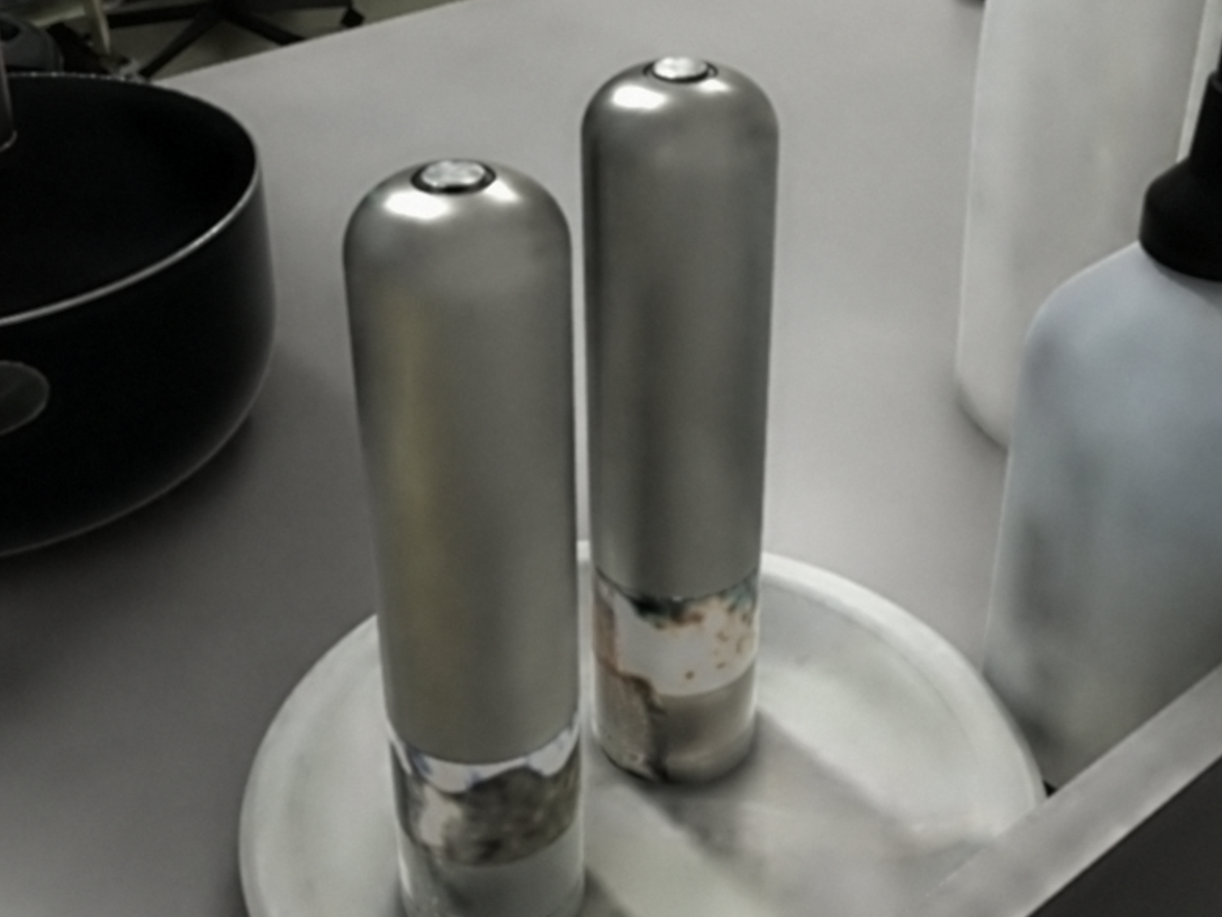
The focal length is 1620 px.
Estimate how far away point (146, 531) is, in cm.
60.7
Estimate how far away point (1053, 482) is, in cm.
44.6
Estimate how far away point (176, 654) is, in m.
0.546
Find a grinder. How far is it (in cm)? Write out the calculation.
Location: (651, 648)
Edges: (591, 664), (755, 671)
Size in the image = √((755 − 591)² + (671 − 664)²) = 164 px
Real size ≈ 4.9 cm
Depth = focal length × real size ÷ size in the image = 1620 × 4.9 ÷ 164 = 48.4 cm
